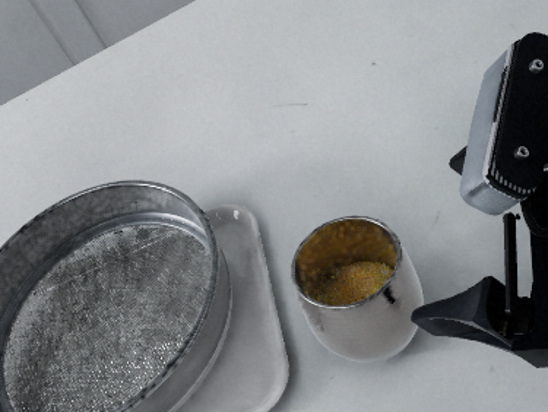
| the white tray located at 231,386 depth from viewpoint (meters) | 0.457 |
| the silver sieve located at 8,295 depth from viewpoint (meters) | 0.553 |
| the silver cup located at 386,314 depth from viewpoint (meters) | 0.387 |
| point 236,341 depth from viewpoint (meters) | 0.480 |
